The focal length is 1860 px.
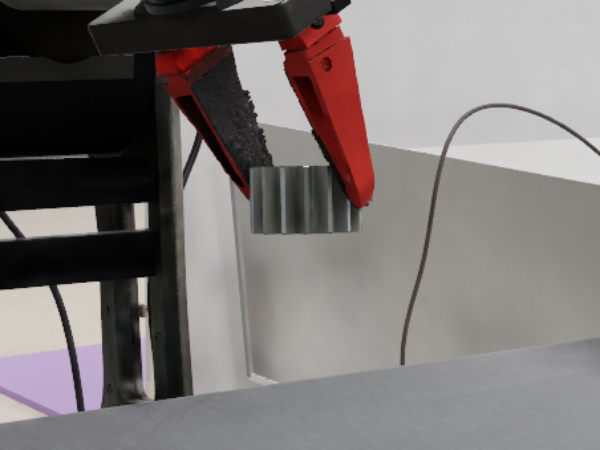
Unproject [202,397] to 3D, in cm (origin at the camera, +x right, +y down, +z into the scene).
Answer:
(-4.9, 8.6, 92.5)

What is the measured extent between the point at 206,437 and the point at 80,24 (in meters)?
0.395

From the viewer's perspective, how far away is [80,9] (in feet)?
3.761

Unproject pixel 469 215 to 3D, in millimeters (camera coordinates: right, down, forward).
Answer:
(223, -12, 2449)

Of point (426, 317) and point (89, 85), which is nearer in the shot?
point (89, 85)

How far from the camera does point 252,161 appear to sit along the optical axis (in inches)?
28.28

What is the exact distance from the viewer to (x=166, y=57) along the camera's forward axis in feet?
2.280

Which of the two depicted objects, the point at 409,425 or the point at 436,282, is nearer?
the point at 409,425

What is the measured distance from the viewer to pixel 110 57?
1.207m

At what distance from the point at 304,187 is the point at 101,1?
1.574 feet

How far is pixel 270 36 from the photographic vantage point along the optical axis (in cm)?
63.3

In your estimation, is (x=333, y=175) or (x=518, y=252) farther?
(x=518, y=252)

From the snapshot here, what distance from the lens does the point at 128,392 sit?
50.88 inches

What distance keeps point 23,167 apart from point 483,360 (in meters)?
0.336

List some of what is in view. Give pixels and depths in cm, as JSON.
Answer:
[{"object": "metallic planetary gear", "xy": [287, 205], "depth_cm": 68.8}]

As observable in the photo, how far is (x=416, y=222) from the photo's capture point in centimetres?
254.4

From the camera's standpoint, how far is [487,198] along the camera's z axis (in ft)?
7.909

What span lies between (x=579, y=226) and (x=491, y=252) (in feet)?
0.580
